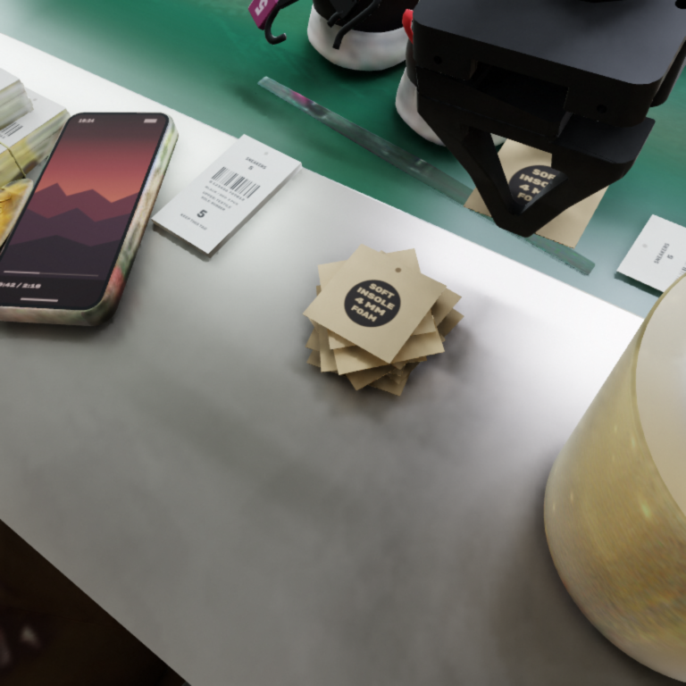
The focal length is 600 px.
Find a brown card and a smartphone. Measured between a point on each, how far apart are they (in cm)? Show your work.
Brown card: pixel (370, 288), depth ≈ 27.9 cm
Smartphone: pixel (115, 162), depth ≈ 35.3 cm
Offset across the image ≈ 16.7 cm
Depth offset = 35.3 - 27.9 = 7.4 cm
Total distance = √(offset across the image² + depth offset²) = √(16.7² + 7.4²) = 18.3 cm
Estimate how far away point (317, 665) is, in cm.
22.6
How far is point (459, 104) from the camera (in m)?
0.178
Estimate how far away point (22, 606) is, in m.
0.534
